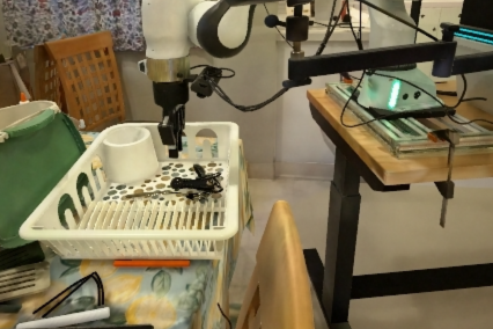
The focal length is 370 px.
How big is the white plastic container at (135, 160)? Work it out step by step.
True size ~ 34.5 cm
Opposite edges: (52, 190), (238, 190)
Size in the image = 238 - 52 = 186 px
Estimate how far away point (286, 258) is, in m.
0.382
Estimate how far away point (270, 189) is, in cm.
221.8
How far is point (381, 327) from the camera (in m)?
1.347
